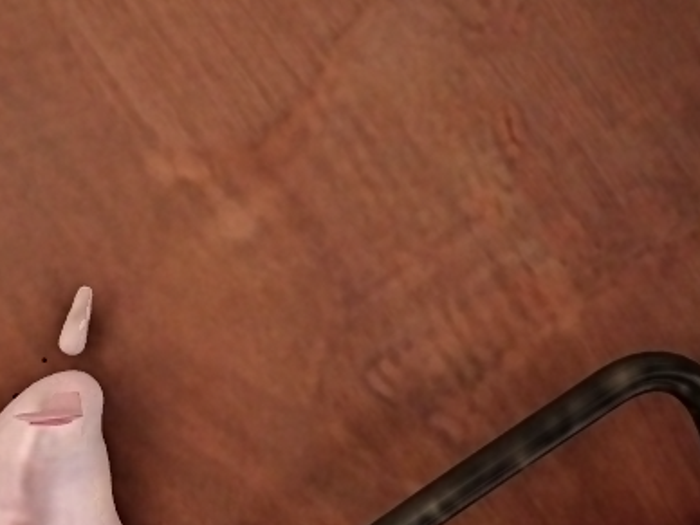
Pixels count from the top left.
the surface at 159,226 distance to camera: 7 inches.
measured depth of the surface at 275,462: 8 inches.
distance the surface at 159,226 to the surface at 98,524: 3 inches.
